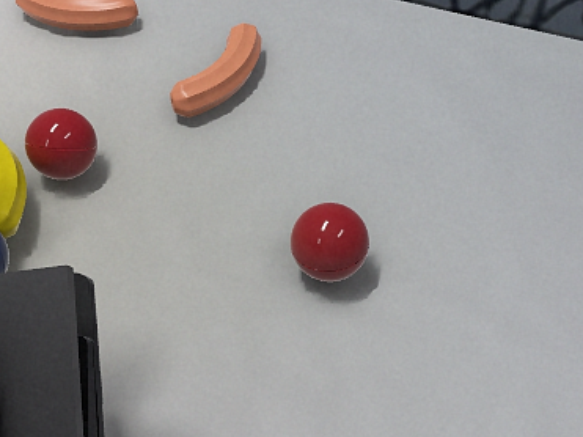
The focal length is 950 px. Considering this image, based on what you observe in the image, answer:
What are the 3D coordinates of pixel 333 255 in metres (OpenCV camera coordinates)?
(0.018, 0.016, 0.405)

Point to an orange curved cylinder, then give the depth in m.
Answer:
[96,16], 0.547 m

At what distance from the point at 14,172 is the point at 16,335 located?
18.5 centimetres

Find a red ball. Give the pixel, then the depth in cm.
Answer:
(337, 230), 40.6 cm

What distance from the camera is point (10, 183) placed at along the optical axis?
440 millimetres

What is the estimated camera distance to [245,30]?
1.724ft

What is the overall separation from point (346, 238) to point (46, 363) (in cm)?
16.6

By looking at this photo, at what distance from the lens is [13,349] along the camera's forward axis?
27.5 centimetres

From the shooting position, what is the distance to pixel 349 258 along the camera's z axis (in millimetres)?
408

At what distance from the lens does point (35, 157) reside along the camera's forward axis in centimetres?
45.6

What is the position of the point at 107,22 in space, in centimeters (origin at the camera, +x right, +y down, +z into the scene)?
(-10.6, -11.3, 54.9)

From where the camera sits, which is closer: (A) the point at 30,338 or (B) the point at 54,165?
(A) the point at 30,338

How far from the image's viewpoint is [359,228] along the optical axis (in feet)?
1.349

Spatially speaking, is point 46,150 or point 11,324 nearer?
point 11,324

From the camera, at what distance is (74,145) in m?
0.454

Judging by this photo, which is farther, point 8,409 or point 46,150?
point 46,150

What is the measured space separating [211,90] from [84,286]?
0.212 meters

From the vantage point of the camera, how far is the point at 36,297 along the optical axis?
0.278 m

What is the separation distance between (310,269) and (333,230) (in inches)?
0.83
